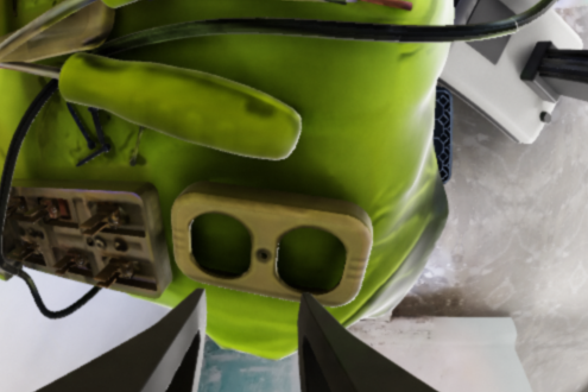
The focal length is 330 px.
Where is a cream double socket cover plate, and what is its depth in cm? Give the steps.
Position in the image: (266, 229)
Opposite edges: (172, 228), (367, 258)
Span in the image = √((367 − 172)² + (258 − 228)²) = 197 px
True span ≈ 8.3 cm
Distance = focal length × true span / span in the image = 330 × 8.3 / 197 = 13.9 cm
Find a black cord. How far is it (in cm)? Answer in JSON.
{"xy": [472, 30], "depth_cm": 8.5}
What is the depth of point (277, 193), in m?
0.13
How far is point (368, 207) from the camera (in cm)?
13.6
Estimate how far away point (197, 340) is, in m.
0.10
